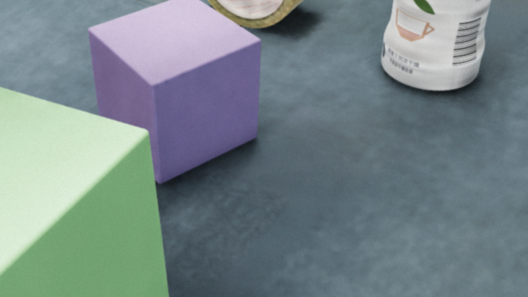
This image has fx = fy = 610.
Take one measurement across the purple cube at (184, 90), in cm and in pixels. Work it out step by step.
Physical size ≈ 9.6 cm
Edges: (155, 5), (208, 160)
Size in pixels = √((208 - 155)² + (160 - 5)²) = 164 px
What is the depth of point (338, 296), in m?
0.278
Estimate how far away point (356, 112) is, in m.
0.389
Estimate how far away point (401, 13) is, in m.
0.391
